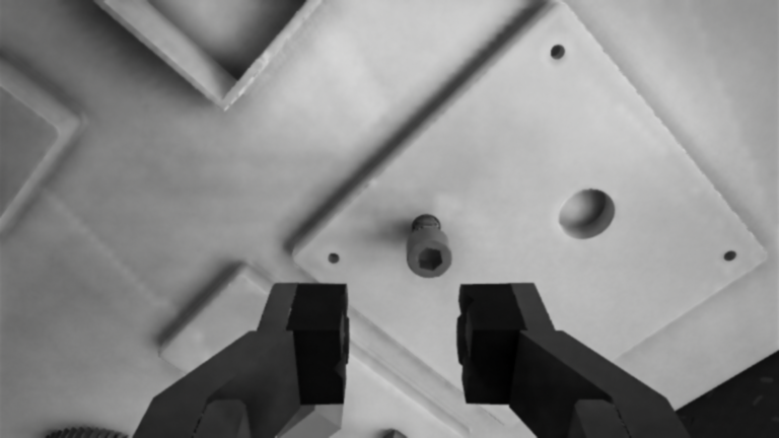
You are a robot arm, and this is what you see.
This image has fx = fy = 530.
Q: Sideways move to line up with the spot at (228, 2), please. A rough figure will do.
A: For the spot at (228, 2): 5 centimeters left.
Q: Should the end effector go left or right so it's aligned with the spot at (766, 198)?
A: Right, that's it.
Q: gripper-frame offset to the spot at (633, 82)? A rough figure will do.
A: Shift 7 centimeters right, 3 centimeters up and 6 centimeters forward.
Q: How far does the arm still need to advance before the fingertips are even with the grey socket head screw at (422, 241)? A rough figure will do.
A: 4 centimeters ahead.
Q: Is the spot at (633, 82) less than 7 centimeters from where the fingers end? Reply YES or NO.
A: NO
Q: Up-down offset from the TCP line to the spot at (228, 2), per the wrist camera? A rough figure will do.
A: A correction of 5 centimeters up.
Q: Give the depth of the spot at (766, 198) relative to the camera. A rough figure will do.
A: Approximately 17 centimeters.
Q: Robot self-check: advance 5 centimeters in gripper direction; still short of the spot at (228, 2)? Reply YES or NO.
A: YES
